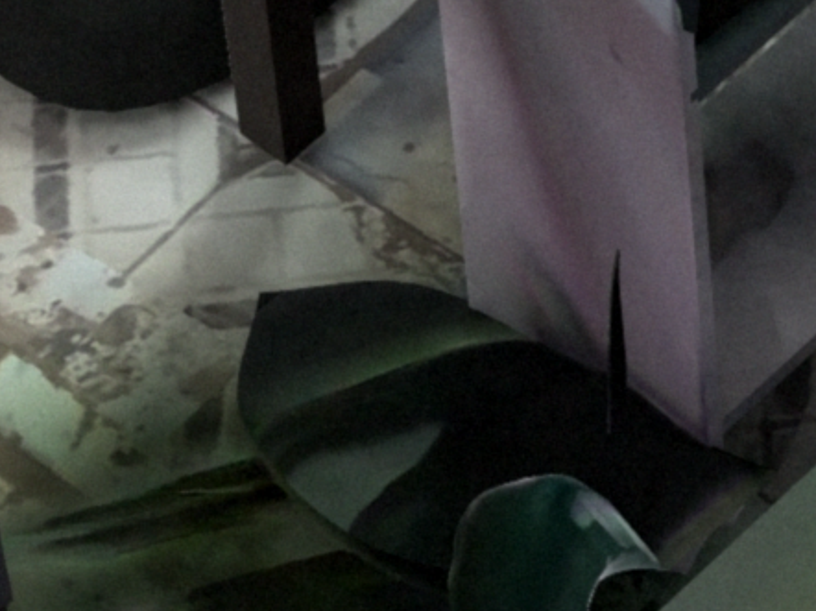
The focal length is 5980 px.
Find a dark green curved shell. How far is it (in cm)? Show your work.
Location: (503, 558)
Edge pixels: (465, 514), (586, 607)
Size in the image = √((586 - 465)² + (607 - 514)²) = 153 px
Real size ≈ 11.1 cm
Distance = focal length × real size / size in the image = 5980 × 11.1 / 153 = 433.8 cm
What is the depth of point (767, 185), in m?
4.421
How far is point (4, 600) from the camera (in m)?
4.321
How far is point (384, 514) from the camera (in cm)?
429.9
